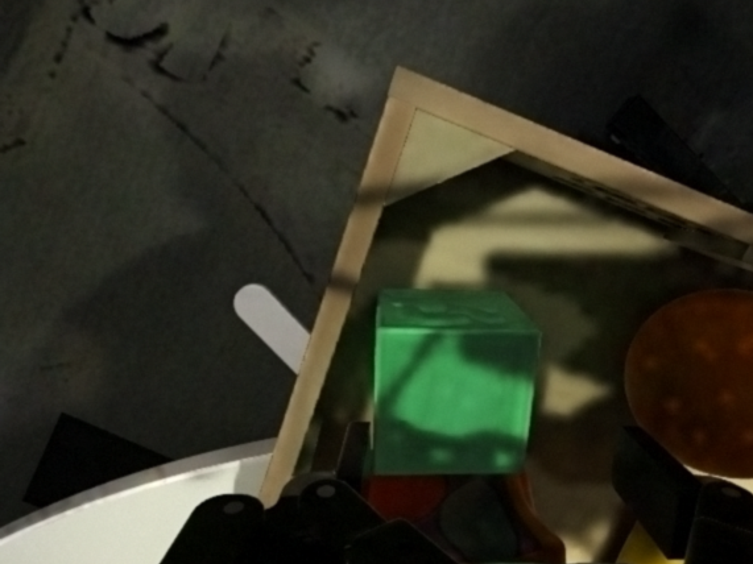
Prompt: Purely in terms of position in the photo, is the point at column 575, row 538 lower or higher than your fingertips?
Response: lower

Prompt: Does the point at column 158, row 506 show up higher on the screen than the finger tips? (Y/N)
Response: N

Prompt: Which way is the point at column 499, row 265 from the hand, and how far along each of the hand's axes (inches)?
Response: right by 0.5 inches, up by 2.1 inches, forward by 1.9 inches

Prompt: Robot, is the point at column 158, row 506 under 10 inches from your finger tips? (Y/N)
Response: Y

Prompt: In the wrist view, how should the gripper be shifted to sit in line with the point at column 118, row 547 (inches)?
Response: left by 6.6 inches, down by 3.3 inches

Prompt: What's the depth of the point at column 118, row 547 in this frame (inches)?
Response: approx. 9.5 inches

